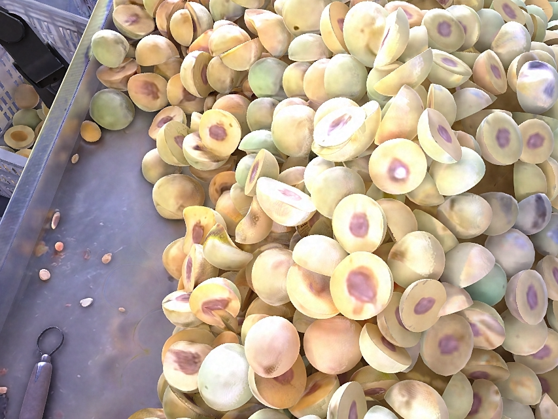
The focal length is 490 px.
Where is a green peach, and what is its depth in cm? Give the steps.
Position in the image: (114, 110)
Endpoints: (97, 123), (126, 95)
Size in the image = sqrt((126 - 97)^2 + (123 - 95)^2) = 40 px
True size: about 6.4 cm
Distance = focal length * true size / size in the image = 490 * 6.4 / 40 = 78.4 cm
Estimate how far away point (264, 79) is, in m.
0.717
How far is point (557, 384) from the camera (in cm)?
62.6
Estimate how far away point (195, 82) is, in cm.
76.8
